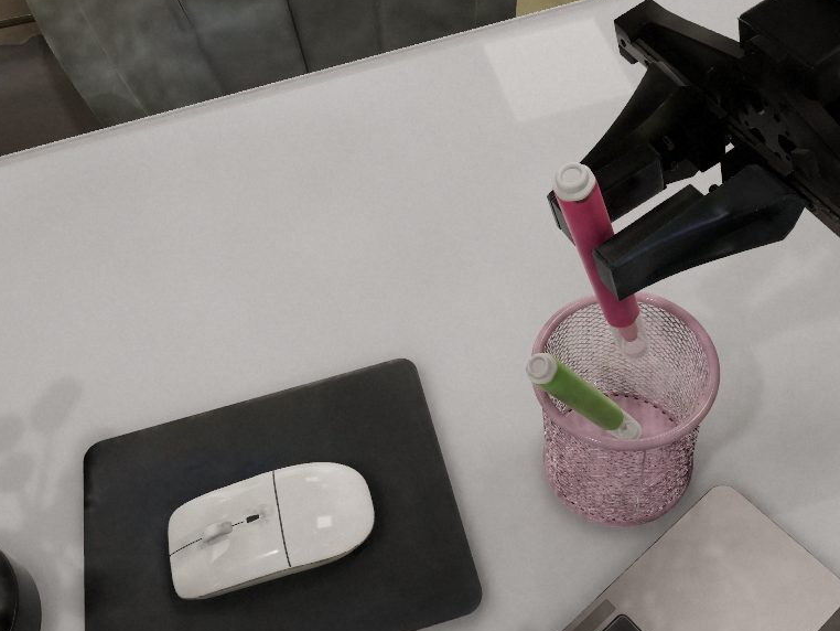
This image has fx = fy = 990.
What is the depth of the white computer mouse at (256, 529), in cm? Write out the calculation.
Real size ≈ 10.7 cm
Edges: (169, 555), (371, 496)
Size in pixels = √((371 − 169)² + (555 − 496)²) = 210 px
Distance = focal length × real size / size in pixels = 990 × 10.7 / 210 = 50.4 cm
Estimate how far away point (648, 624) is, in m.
0.472
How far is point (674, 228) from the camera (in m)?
0.339
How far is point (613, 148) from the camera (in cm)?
36.0
